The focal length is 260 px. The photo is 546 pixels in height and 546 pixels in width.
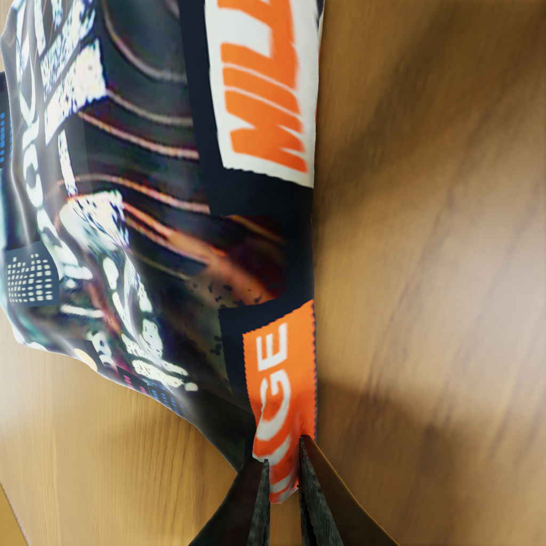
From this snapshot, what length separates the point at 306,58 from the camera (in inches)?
2.31

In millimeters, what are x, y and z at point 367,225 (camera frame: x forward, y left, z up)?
(71, -26, 13)

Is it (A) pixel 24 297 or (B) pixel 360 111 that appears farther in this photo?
(A) pixel 24 297

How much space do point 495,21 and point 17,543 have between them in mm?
674

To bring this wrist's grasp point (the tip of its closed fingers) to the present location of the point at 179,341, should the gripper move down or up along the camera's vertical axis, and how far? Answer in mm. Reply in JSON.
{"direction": "up", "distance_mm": 37}

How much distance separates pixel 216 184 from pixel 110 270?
78mm

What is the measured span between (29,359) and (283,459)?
31.9 cm

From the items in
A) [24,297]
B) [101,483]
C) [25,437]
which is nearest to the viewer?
[24,297]

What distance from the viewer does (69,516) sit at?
248mm

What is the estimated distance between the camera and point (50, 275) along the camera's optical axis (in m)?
0.135

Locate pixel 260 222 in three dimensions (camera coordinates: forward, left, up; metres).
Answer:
(0.057, 0.003, 0.011)

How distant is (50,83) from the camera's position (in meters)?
0.085

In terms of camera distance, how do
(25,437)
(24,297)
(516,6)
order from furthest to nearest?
1. (25,437)
2. (24,297)
3. (516,6)

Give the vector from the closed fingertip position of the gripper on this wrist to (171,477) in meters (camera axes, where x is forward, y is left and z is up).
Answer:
(0.057, 0.059, -0.054)

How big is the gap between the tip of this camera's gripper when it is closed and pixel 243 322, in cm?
5.0

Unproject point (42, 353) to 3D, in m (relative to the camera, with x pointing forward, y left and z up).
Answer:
(0.236, 0.213, -0.074)

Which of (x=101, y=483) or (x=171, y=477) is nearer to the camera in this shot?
(x=171, y=477)

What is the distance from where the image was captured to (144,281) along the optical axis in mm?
75

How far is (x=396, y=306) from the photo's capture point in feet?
0.226

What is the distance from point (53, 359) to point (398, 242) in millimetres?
283

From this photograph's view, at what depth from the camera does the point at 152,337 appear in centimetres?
8.4

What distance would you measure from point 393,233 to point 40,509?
0.490 m

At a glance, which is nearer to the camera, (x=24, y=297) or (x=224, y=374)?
(x=224, y=374)

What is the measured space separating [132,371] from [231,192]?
11.7 centimetres

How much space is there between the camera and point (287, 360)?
6.9 centimetres

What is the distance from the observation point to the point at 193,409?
102mm

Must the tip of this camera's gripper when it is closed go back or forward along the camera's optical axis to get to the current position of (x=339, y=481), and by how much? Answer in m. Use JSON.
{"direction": "back", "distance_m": 0.027}
